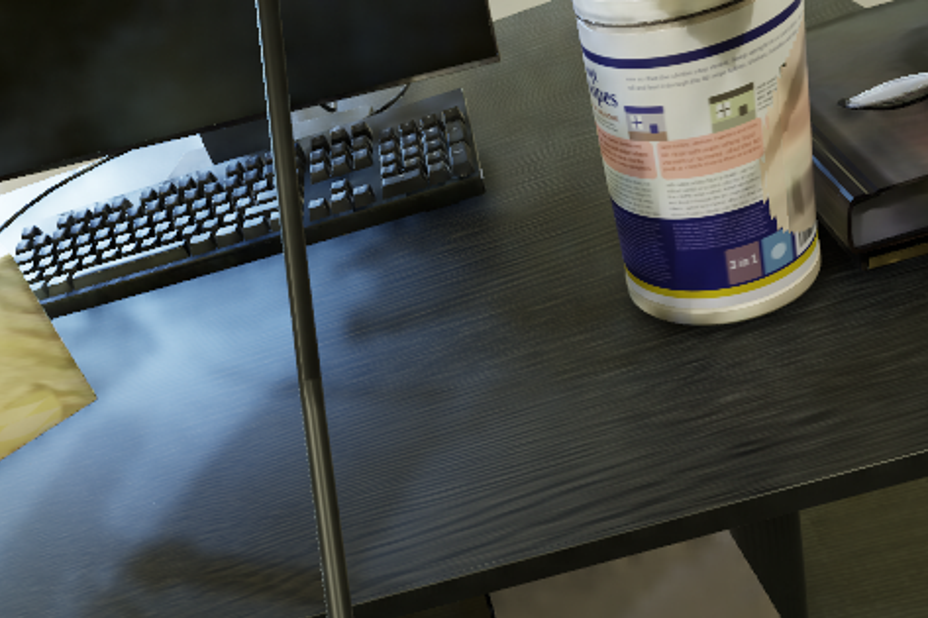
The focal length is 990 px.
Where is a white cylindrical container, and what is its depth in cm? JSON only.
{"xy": [721, 173], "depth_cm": 50.3}
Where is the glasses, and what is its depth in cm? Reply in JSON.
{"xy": [915, 83], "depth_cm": 55.9}
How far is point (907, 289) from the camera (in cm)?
53.6
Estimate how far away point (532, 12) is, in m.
1.081
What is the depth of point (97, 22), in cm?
80.3
